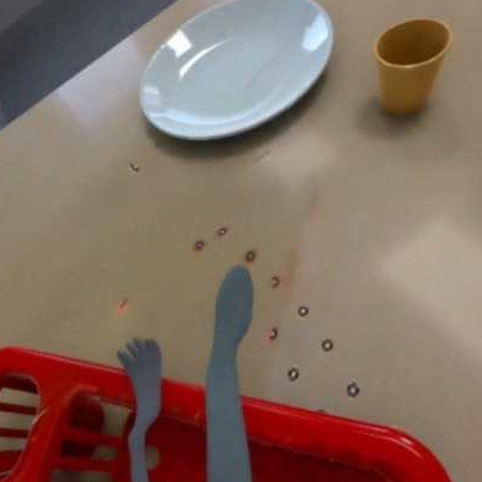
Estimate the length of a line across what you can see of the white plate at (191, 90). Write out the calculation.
Real size ≈ 19.5 cm
Edges: (143, 112), (329, 19)
Apparent size = √((329 - 143)² + (112 - 19)²) = 208 px
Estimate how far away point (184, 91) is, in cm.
39.3
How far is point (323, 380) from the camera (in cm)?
23.2
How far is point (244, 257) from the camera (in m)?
0.29
